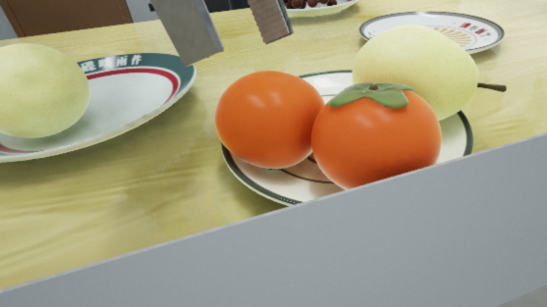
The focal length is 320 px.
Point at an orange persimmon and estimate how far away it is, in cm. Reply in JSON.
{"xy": [267, 127], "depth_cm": 17.9}
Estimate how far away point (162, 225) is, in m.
0.184
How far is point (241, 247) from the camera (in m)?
0.128
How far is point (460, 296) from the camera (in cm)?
21.7
